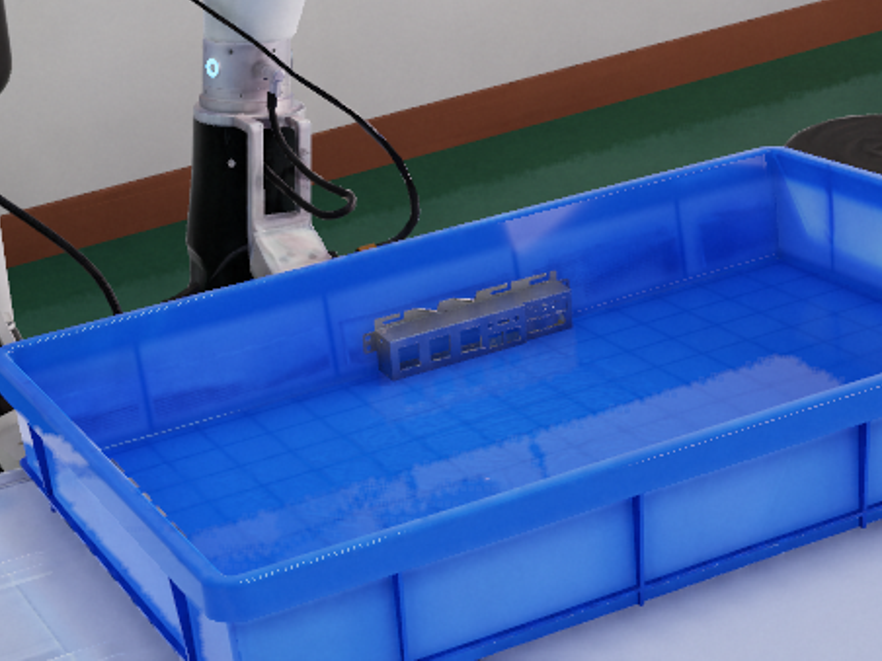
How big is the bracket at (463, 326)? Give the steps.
Real span: about 12.8 cm
Edges: (376, 352), (571, 296)
Span in pixels = sqrt((571 - 376)^2 + (352 - 296)^2) = 203 px
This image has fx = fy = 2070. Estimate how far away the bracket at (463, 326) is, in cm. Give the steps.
Distance = focal length * real span / span in pixels = 2070 * 12.8 / 203 = 130.5 cm
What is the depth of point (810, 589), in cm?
93.7
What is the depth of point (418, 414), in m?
1.175
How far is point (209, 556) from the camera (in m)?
1.039
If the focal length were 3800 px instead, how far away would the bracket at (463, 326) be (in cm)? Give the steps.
Distance = focal length * real span / span in pixels = 3800 * 12.8 / 203 = 239.6 cm
